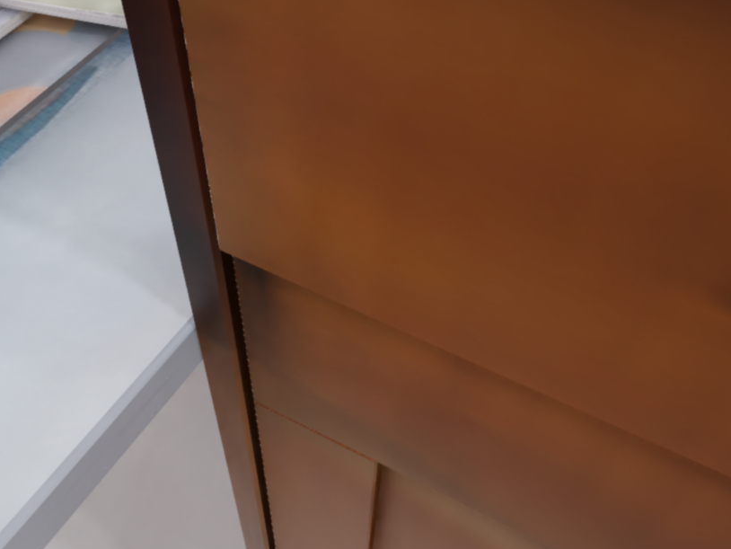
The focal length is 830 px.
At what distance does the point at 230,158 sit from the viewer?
22.7 cm

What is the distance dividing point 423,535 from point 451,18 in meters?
0.29

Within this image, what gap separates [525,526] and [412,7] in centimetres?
22.1

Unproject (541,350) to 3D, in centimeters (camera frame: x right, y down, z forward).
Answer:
(4.7, 2.0, 22.3)

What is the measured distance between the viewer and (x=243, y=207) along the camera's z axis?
0.790ft

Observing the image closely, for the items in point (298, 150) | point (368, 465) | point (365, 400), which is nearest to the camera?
point (298, 150)

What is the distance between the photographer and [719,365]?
0.638ft

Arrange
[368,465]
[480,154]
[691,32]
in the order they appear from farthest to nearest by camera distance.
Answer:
[368,465]
[480,154]
[691,32]

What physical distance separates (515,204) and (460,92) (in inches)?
1.20

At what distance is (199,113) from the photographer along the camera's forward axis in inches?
8.62

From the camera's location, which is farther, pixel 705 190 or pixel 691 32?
pixel 705 190

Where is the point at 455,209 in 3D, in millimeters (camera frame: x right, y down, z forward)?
(22, -16, 199)

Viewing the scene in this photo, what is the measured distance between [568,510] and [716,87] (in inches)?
7.43

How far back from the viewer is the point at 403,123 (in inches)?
7.33

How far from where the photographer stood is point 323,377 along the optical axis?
0.31 metres

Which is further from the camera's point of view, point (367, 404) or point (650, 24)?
point (367, 404)

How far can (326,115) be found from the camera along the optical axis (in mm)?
196

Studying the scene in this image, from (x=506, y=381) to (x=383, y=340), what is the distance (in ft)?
0.14

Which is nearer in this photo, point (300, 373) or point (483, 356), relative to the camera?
point (483, 356)

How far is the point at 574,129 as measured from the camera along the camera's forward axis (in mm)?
165

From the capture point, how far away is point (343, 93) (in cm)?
18.8

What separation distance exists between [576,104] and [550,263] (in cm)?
4.7

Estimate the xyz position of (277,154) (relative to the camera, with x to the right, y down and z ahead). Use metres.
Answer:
(-0.023, -0.031, 0.216)
